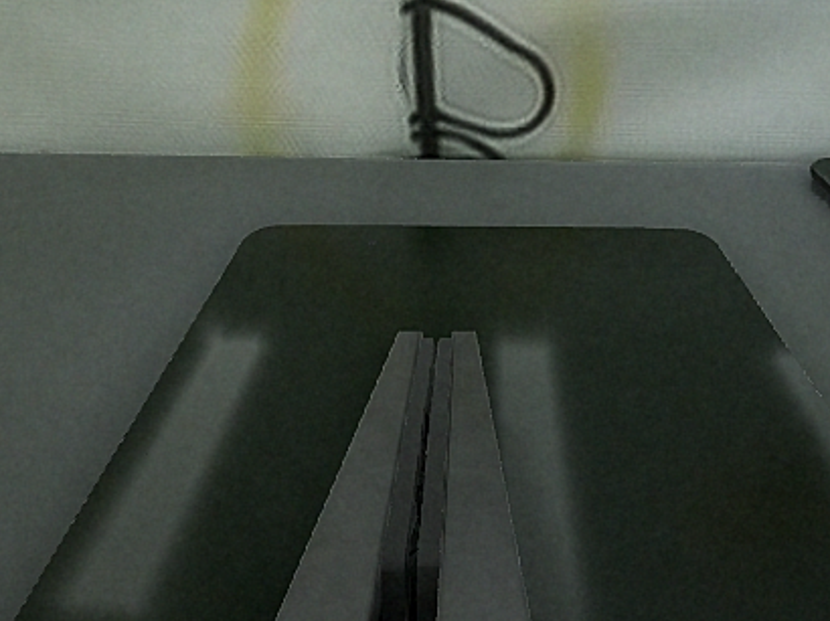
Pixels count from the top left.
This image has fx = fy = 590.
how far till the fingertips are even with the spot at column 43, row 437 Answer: 1.0 cm
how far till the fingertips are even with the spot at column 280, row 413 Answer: 0.9 cm
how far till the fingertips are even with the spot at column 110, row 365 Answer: 3.0 cm
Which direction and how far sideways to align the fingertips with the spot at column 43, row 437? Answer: 7.8 cm left
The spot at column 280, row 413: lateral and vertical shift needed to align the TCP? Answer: 3.1 cm left, 0.8 cm down
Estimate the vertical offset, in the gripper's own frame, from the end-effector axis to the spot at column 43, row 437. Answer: 1.4 cm down
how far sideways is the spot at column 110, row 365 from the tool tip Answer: 7.5 cm left
